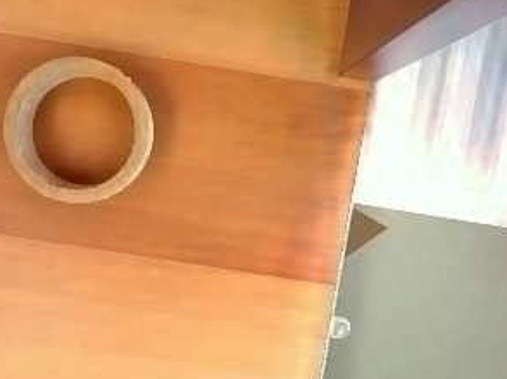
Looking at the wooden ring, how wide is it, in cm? 4.0 centimetres
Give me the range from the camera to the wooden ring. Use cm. 15.8 centimetres
